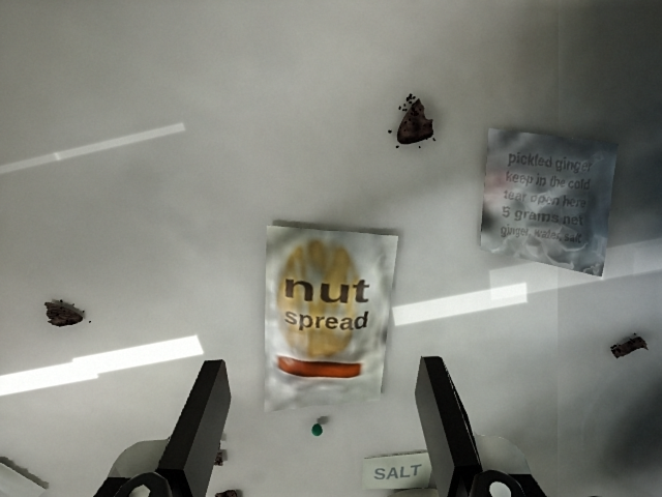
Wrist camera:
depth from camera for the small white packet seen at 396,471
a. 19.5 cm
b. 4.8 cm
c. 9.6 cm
a.

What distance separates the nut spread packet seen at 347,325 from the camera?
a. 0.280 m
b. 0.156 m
b.

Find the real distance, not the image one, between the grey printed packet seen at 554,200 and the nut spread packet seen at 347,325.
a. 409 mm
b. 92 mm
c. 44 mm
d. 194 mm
b.

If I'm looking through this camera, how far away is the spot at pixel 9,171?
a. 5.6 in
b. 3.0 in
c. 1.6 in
a.

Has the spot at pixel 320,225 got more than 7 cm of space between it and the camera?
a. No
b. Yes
b.

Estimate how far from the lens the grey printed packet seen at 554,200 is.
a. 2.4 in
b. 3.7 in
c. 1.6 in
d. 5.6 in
d.

